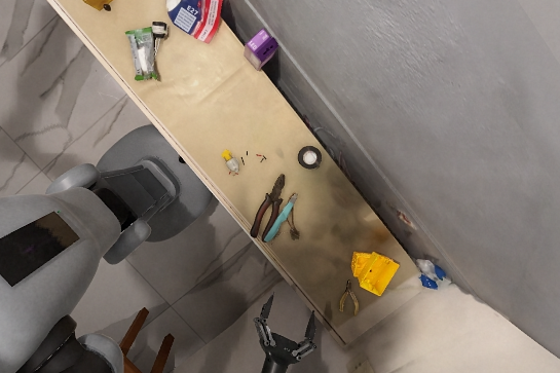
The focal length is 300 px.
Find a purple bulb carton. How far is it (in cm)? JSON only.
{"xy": [263, 51], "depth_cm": 71.6}
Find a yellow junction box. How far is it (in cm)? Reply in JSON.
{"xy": [378, 273], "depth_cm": 87.0}
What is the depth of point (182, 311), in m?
1.862
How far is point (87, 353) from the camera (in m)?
0.484
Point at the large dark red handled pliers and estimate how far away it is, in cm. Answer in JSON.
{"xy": [270, 196], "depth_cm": 87.5}
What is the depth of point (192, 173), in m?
1.459
